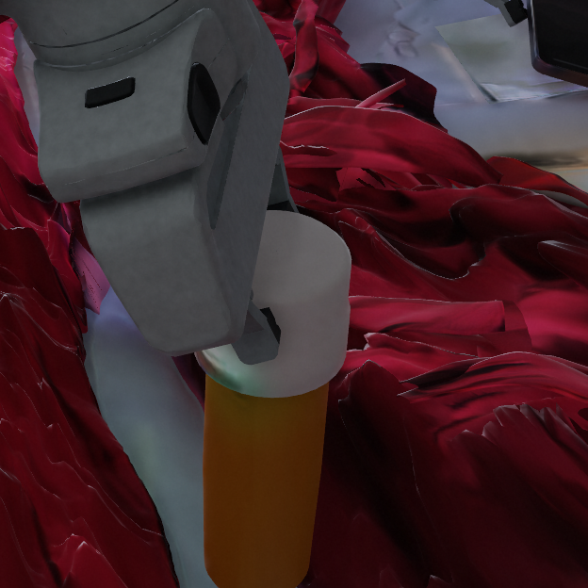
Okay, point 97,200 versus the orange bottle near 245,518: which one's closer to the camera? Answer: point 97,200
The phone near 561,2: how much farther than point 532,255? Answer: 34.0 centimeters
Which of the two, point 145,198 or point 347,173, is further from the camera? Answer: point 347,173
